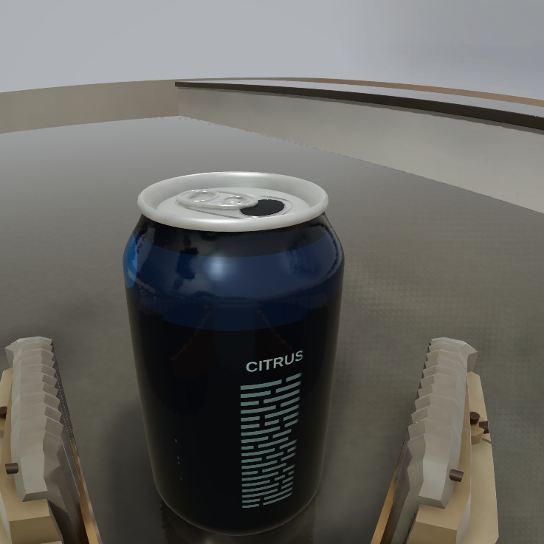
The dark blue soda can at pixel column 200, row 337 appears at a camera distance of 5 inches.
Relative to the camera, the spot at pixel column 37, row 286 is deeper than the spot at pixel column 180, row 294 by 9 inches.
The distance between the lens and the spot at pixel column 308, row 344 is 5 inches.
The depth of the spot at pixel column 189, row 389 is 5 inches.
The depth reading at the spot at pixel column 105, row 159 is 33 inches.
